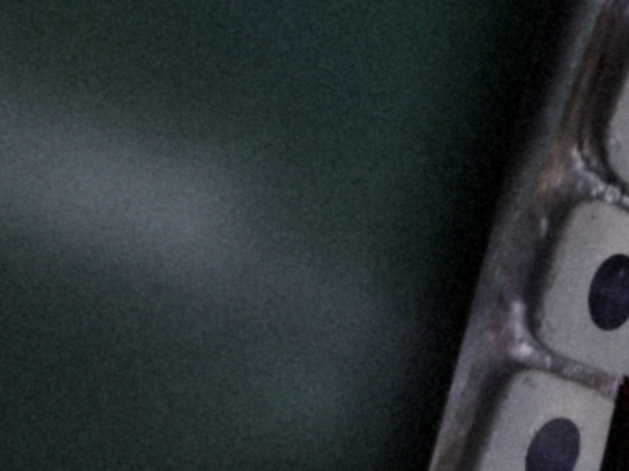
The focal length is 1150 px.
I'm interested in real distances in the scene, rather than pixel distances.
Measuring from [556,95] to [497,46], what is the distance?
2.6 cm

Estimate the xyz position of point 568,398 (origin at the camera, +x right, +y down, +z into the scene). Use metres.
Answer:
(0.059, 0.038, 0.273)

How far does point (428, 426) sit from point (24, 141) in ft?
0.44

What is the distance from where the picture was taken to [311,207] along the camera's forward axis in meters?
0.26

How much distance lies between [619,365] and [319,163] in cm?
9.1

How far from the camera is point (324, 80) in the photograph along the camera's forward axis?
25.3 cm

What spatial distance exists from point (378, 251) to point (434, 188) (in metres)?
0.02

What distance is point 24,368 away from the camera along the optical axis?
8.65 inches

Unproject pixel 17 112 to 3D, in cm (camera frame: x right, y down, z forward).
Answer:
(-5.4, -2.3, 21.0)

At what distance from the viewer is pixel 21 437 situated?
0.728ft

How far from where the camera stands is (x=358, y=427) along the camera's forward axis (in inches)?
10.96

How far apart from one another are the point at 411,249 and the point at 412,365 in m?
0.03

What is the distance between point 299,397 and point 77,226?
0.07 metres

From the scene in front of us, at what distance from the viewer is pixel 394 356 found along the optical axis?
0.923 ft

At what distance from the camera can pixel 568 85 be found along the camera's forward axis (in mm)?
266

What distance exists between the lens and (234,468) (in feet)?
0.84

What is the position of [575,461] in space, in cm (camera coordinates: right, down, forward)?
(6.3, 5.4, 27.9)

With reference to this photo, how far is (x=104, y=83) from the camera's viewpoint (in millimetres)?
220

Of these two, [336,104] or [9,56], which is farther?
[336,104]
